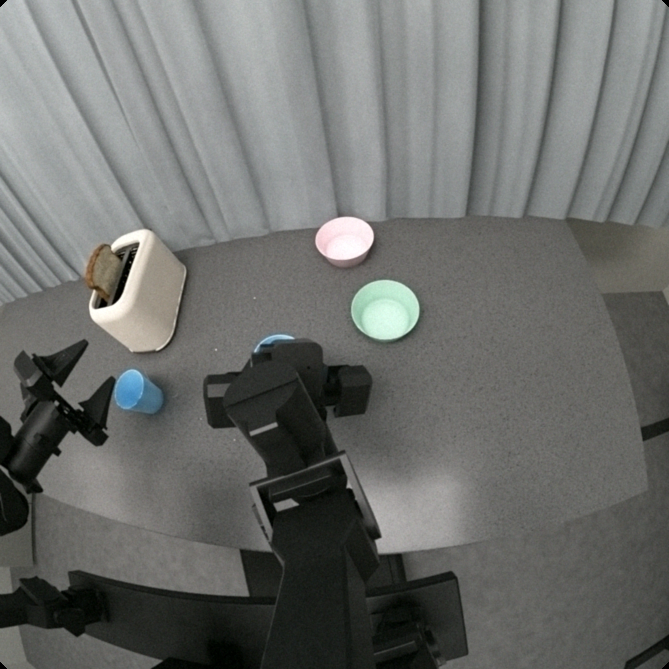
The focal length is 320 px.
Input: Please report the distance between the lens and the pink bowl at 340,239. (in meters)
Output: approximately 0.674 metres
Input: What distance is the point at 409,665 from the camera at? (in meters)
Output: approximately 0.151 metres
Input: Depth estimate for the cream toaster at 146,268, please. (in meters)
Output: approximately 0.545 metres
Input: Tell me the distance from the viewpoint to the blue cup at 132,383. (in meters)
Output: approximately 0.544 metres
